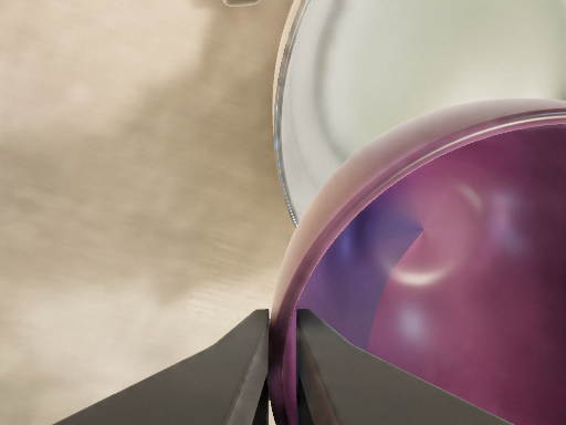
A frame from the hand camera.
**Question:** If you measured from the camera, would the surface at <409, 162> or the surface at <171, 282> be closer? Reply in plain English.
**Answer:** The surface at <409, 162>.

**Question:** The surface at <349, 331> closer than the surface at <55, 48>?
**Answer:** yep

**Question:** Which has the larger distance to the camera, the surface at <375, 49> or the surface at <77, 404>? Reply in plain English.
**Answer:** The surface at <77, 404> is the farther one.

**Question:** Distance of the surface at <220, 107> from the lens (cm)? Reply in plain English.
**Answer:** Around 25.8 cm.

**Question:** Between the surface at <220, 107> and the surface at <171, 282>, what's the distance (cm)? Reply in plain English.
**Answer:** About 8.7 cm apart.

